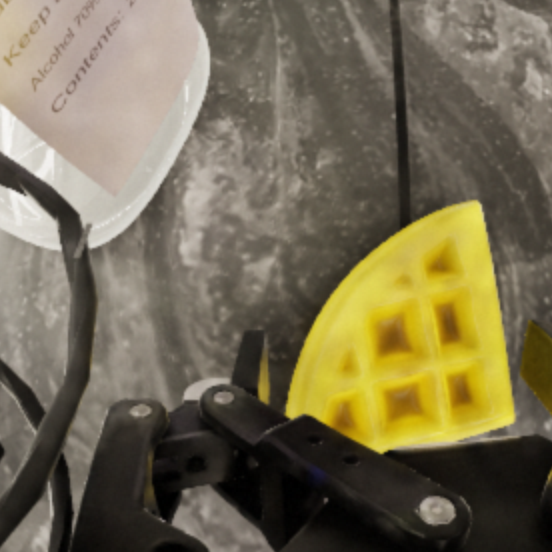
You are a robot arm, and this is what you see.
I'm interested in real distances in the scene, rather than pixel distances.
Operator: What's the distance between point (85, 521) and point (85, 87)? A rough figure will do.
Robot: Roughly 0.09 m in a straight line.
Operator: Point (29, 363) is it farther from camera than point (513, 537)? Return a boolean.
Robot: true
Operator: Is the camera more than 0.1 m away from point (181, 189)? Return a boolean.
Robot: true
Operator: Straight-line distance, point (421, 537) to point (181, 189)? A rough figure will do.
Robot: 0.16 m
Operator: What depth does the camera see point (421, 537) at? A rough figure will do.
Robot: About 0.07 m.
